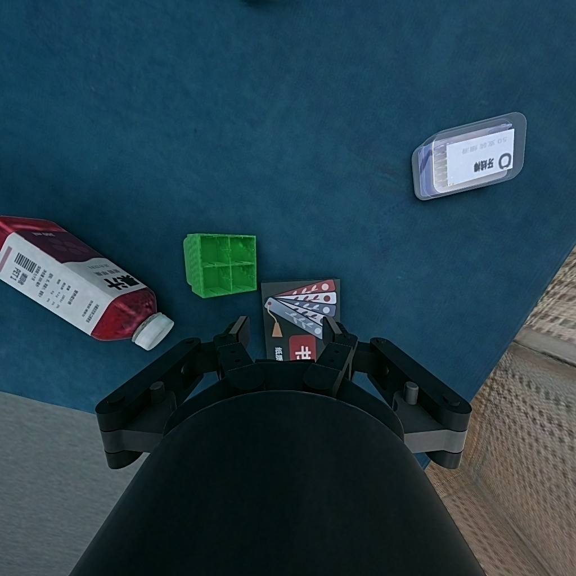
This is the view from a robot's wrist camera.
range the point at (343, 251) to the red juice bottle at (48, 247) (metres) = 0.308
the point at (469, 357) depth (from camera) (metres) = 0.282
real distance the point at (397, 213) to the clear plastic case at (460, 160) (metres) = 0.068
